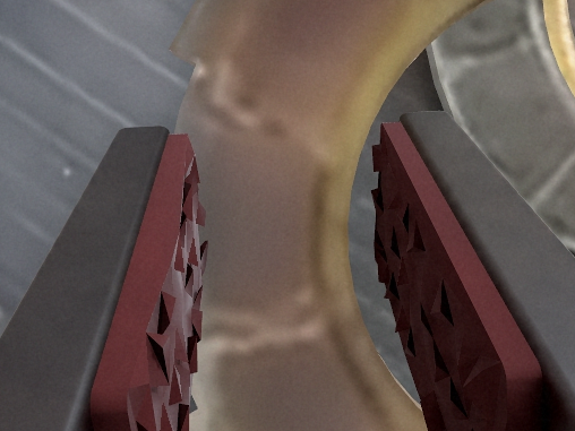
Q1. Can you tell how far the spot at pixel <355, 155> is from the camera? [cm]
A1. roughly 7.3 cm

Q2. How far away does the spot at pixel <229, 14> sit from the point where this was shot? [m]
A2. roughly 0.073 m

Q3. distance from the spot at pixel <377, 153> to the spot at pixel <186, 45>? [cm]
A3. roughly 2.4 cm

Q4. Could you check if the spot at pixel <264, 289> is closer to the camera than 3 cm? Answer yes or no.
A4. no

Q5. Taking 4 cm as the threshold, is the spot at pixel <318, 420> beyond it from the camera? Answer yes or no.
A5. yes

